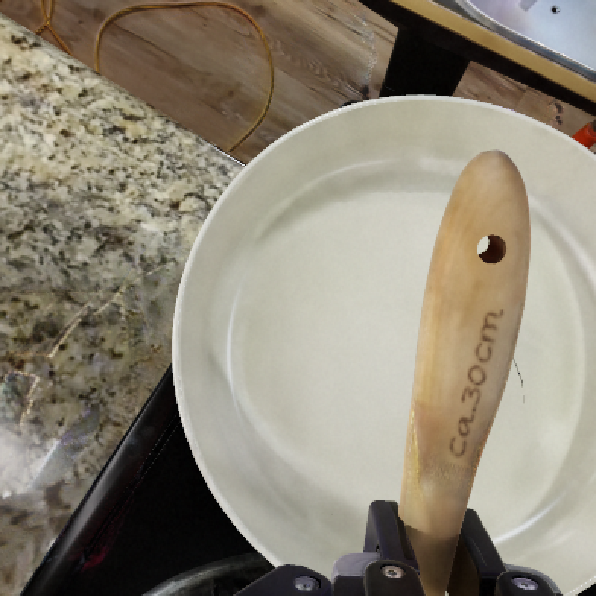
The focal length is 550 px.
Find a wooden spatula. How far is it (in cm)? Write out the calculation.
Pixel: (462, 318)
Edges: (413, 376), (503, 392)
Apparent size = √((503 - 413)² + (392 - 376)²) = 91 px
Real size ≈ 2.1 cm
Distance from the camera = focal length · real size / apparent size = 550 · 2.1 / 91 = 12.7 cm
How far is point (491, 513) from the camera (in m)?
0.34
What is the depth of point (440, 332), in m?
0.13
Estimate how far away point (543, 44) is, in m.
0.41
